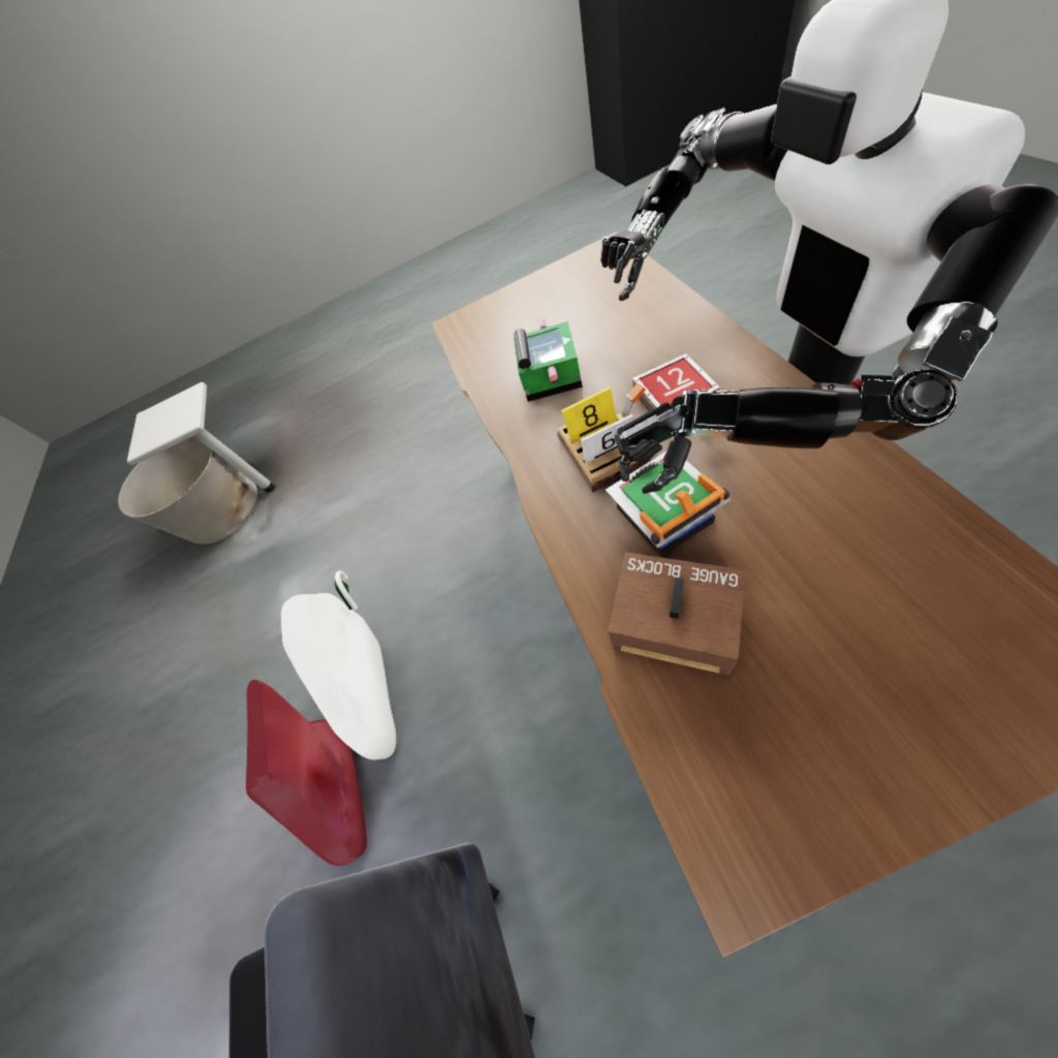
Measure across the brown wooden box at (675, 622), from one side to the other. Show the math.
Real span: about 16.2 cm
Edges: (670, 662), (685, 561)
Apparent span = sqrt((685 - 670)^2 + (662 - 561)^2) = 102 px
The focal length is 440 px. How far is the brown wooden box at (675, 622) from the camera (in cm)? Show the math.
Depth = focal length * real span / apparent span = 440 * 16.2 / 102 = 69.9 cm
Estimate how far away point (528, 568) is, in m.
1.736
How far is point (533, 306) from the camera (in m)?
1.333
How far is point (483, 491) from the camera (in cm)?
199.5
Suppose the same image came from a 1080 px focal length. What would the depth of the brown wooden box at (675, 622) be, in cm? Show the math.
Depth = focal length * real span / apparent span = 1080 * 16.2 / 102 = 171.5 cm
